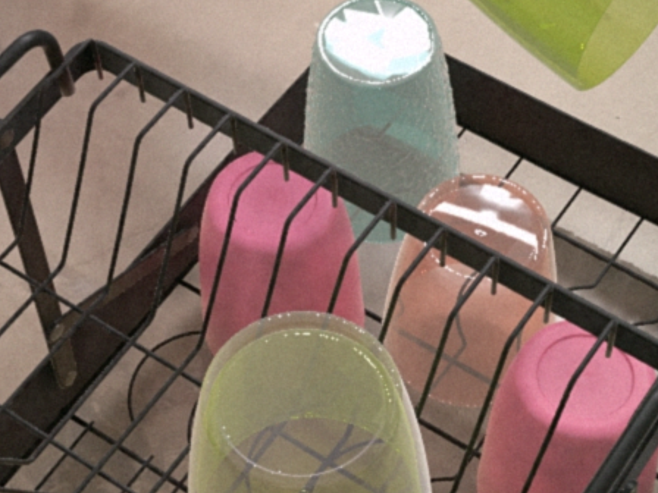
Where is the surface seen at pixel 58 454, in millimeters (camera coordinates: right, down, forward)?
(-132, 102, 838)

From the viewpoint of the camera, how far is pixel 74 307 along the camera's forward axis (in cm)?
65.4

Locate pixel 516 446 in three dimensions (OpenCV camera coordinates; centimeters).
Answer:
(7.8, 8.3, 71.8)

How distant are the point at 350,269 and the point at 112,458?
0.513 feet

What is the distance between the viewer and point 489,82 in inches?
34.12

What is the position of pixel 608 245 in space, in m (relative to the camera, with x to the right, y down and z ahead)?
(0.145, 0.000, 0.896)

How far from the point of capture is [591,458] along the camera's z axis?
0.700 meters

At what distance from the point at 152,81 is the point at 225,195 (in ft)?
0.388

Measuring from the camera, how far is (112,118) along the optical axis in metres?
0.950

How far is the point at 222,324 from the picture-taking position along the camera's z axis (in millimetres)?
798

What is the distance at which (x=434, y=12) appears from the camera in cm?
98.6

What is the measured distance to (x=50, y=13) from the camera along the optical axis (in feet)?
3.259

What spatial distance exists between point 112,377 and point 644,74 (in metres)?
0.341

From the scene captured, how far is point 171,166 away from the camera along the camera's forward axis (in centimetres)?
93.1

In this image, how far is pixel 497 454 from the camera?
739mm
